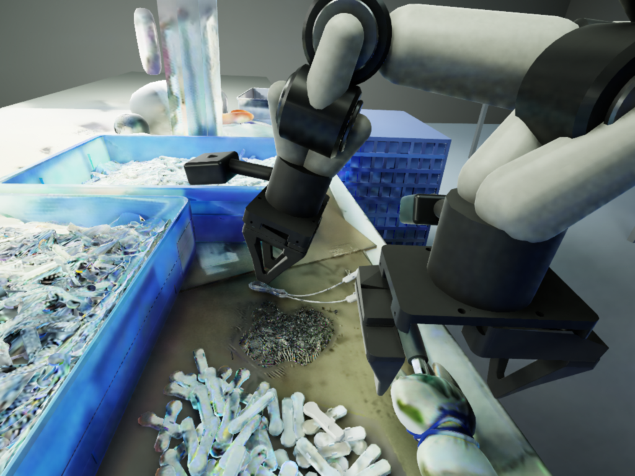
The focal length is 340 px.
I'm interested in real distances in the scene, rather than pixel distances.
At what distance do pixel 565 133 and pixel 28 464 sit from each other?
28.7 cm

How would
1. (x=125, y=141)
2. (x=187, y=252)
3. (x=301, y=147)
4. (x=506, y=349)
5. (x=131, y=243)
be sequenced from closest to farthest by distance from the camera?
(x=506, y=349) → (x=301, y=147) → (x=131, y=243) → (x=187, y=252) → (x=125, y=141)

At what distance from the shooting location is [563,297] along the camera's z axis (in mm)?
184

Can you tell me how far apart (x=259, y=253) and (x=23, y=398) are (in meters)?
0.210

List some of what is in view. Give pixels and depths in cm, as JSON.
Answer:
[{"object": "flat rectangular sheet", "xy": [205, 270], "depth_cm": 43.8}, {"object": "small white plastic stick", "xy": [289, 433], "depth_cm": 26.0}, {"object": "white cable", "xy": [348, 279], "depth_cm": 43.8}]

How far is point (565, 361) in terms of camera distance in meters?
0.184

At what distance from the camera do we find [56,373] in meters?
0.218

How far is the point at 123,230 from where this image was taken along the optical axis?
15.29 inches

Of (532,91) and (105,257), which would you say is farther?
(105,257)

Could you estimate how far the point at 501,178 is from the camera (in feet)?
0.490

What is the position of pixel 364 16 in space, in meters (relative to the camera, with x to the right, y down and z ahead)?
(0.031, -0.148, 0.227)

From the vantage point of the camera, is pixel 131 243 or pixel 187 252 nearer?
pixel 131 243

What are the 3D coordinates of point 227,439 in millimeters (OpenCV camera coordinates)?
(-66, 147, 248)

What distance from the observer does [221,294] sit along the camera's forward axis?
0.403m

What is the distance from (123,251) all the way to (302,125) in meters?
0.234

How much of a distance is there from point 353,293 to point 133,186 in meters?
0.310

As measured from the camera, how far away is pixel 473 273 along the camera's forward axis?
0.166 metres

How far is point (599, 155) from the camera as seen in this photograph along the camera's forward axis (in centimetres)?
12.5
